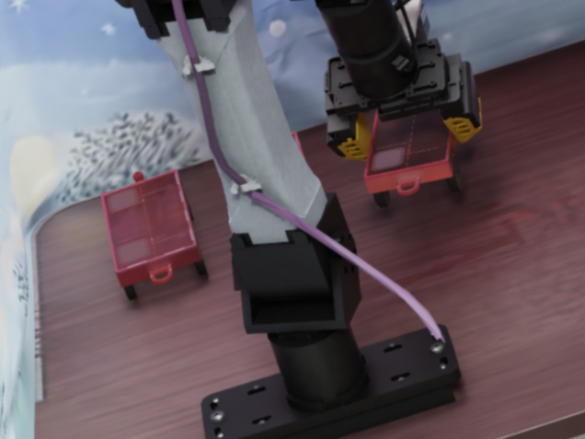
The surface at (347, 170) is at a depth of one hundred ninety-nine centimetres.
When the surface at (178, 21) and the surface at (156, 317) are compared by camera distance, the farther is the surface at (156, 317).
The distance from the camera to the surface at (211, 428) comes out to one hundred sixty-five centimetres.
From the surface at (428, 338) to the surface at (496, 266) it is fourteen centimetres.
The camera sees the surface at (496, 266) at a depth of one hundred seventy-eight centimetres.
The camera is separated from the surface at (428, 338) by one hundred sixty-seven centimetres.
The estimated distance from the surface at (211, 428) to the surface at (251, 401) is four centimetres.
